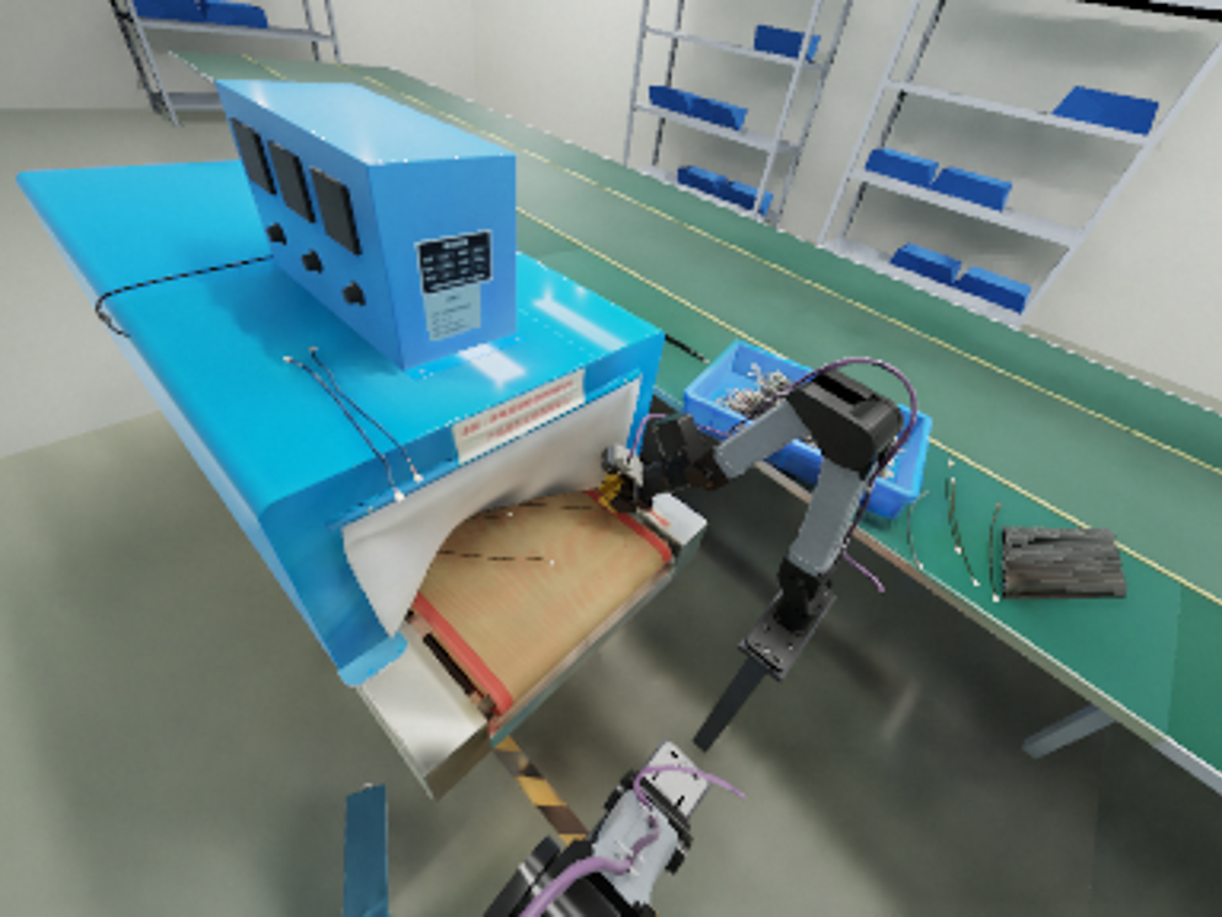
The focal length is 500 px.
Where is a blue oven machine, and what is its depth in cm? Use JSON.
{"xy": [297, 221], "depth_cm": 64.9}
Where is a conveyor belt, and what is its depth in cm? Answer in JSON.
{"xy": [507, 619], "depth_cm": 76.8}
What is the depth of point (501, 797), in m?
1.087
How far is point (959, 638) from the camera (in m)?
1.573
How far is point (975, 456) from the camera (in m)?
1.064
